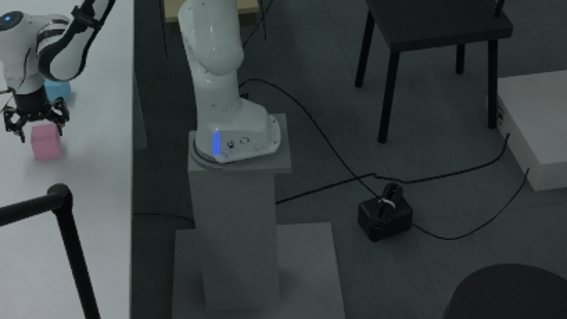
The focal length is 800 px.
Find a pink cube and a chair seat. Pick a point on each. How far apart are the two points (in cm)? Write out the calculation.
Pink cube: at (47, 144), depth ≈ 191.2 cm
Chair seat: at (393, 2), depth ≈ 285.0 cm
Offset across the image ≈ 113.0 cm
Depth offset = 285.0 - 191.2 = 93.8 cm
Straight-line distance = √(offset across the image² + depth offset²) = √(113.0² + 93.8²) = 146.9 cm
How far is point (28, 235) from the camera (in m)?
1.75
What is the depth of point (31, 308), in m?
1.59
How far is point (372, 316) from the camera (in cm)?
237.6
